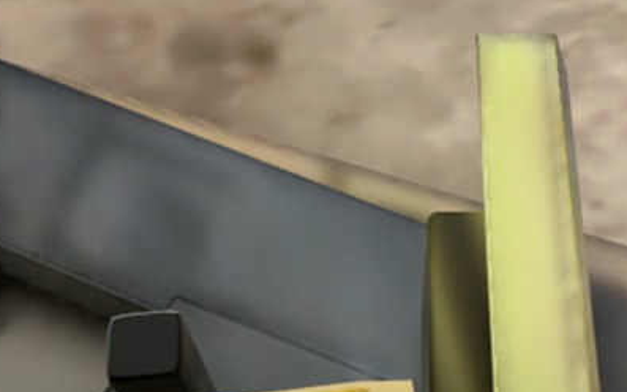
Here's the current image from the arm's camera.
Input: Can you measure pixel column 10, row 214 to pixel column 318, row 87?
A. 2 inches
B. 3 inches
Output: B
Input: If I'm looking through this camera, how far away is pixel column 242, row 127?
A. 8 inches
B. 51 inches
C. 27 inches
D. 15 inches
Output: A
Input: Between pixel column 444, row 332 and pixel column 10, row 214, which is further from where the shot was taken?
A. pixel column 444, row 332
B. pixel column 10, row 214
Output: B
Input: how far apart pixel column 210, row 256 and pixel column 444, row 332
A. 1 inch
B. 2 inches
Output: B
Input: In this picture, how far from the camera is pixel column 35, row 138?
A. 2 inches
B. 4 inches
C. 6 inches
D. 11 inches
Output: C
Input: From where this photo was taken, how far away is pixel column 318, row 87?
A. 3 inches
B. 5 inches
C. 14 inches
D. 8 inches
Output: D
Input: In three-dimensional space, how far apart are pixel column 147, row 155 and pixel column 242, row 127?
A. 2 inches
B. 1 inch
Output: A
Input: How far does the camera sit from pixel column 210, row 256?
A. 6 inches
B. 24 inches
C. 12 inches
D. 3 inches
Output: A
